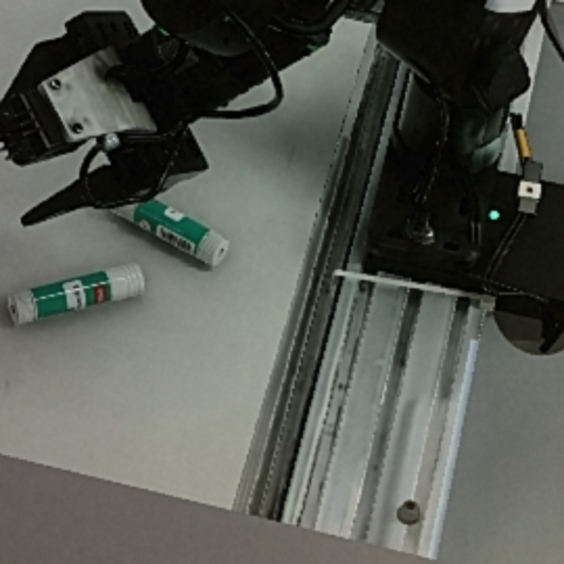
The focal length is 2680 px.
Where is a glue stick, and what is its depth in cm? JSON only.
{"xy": [212, 251], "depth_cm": 164.7}
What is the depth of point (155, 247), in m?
1.665
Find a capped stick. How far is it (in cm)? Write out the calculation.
Location: (34, 297)
Opposite edges: (10, 309), (112, 284)
Size in pixels = √((112 - 10)² + (309 - 284)²) = 105 px
True size ≈ 6.4 cm
Depth = focal length × true size / size in pixels = 2680 × 6.4 / 105 = 163.4 cm
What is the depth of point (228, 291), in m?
1.648
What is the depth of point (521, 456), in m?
1.578
